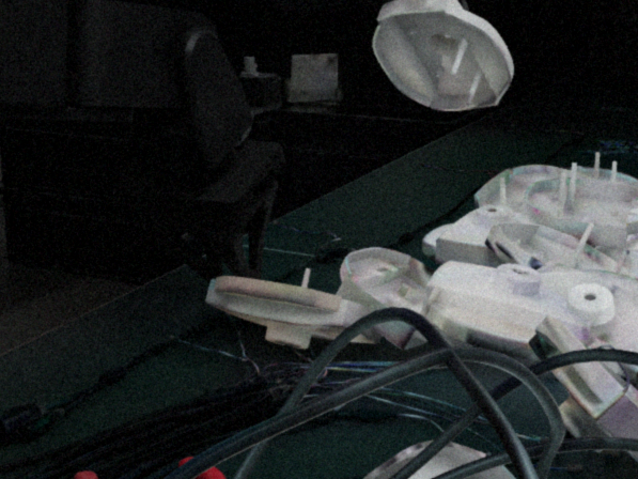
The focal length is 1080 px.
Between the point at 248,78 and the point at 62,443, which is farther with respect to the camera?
the point at 248,78

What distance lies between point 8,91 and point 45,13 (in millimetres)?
46

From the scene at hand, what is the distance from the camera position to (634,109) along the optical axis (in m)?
1.715

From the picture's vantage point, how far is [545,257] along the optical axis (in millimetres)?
839

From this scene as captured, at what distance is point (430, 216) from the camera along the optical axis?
107.9cm

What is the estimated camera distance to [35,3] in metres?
0.552

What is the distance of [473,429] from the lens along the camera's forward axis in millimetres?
620

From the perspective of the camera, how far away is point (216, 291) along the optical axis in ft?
2.352

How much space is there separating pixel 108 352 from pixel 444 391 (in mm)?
226

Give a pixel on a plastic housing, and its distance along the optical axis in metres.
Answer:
(277, 303), 0.698 metres

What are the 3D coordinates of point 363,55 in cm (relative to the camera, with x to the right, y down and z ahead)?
(6.7, -27.5, 161.2)

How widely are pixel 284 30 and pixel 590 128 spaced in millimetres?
478

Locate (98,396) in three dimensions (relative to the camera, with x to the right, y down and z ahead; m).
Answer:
(-0.135, 0.096, 0.654)

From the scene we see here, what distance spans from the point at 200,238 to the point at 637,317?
3.909ft

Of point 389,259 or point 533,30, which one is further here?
point 533,30

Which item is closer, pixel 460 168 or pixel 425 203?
pixel 425 203

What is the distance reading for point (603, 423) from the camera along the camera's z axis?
508mm

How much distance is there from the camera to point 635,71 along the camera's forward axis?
202.3cm
